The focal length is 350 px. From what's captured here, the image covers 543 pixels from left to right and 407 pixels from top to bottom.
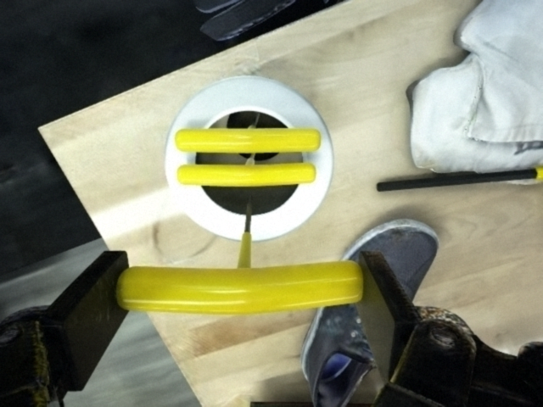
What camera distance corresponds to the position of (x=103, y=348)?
9.9 centimetres

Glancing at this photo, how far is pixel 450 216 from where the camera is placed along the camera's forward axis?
0.383 m

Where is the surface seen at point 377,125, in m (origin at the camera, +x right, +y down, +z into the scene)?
(0.106, -0.078, 0.349)

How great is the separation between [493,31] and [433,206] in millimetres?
170

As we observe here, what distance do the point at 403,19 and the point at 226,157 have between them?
204 millimetres

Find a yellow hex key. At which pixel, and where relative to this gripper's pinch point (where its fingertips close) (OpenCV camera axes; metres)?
[327,281], offset (0.026, 0.003, -0.021)

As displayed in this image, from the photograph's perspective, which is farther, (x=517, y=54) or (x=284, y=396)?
(x=284, y=396)

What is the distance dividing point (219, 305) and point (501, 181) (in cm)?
36.4

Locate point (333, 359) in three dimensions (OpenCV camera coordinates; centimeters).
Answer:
(7.6, 19.0, 42.6)

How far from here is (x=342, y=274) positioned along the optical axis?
109mm

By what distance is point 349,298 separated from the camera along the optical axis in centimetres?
10.9

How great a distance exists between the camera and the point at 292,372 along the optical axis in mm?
456

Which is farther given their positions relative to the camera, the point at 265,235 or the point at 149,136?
the point at 149,136

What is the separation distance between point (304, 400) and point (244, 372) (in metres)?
0.093

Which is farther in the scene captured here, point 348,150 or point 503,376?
point 348,150

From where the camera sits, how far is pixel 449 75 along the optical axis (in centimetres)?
30.3

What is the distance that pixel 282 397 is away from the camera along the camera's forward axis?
0.470 m

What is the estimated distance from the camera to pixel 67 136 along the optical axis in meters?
0.353
